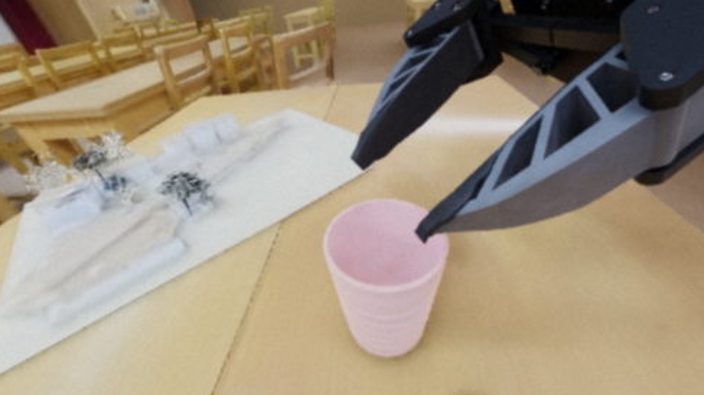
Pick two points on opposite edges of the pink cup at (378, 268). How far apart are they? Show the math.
True span ≈ 11.2 cm
Edge pixels: (356, 339), (400, 200)
Span in the image = √((400 − 356)² + (339 − 200)²) = 146 px
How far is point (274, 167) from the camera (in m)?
0.467
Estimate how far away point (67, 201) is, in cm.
36.7
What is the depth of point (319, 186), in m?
0.408
